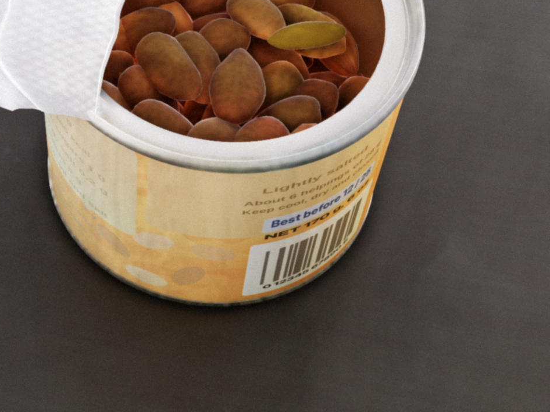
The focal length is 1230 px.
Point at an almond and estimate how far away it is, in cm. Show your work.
Location: (181, 72)
Endpoints: (150, 81), (187, 54)
Size in the image = √((187 − 150)² + (81 − 54)²) = 46 px
Physical size ≈ 1.1 cm
Depth = focal length × physical size ÷ size in the image = 1230 × 1.1 ÷ 46 = 29.4 cm
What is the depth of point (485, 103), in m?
0.331
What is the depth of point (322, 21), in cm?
28.7
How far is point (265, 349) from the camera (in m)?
0.288
